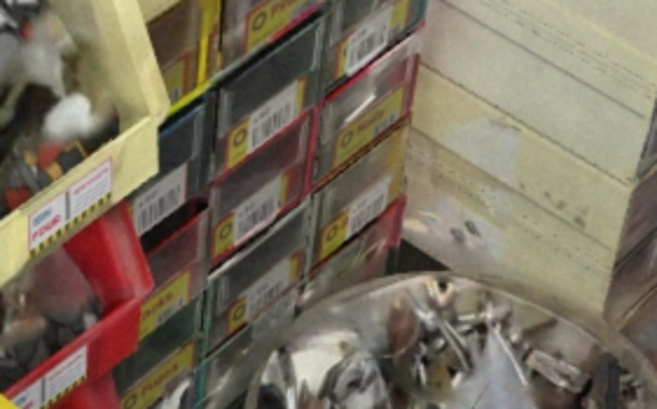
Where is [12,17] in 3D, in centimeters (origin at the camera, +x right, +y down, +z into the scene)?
(-11.3, -6.7, 80.6)

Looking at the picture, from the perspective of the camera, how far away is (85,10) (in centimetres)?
81.1

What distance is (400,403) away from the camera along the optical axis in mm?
1096

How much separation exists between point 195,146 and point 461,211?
267 mm

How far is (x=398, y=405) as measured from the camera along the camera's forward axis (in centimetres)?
109.4

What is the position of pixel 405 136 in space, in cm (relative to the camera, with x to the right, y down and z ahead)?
(3.9, -3.4, 115.6)

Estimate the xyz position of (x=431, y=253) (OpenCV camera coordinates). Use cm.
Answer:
(5.6, 2.7, 124.8)

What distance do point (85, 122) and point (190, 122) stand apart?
156 mm

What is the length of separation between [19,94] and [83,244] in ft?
0.34

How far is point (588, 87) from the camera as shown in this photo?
110.1 centimetres

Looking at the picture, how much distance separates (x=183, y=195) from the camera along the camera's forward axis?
99.4cm

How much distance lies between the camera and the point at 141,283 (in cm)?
88.6

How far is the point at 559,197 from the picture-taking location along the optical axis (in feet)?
3.80

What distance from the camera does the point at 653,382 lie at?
113.2 centimetres

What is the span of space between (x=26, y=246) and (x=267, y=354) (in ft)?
1.14

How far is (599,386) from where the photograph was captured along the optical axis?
114.2cm
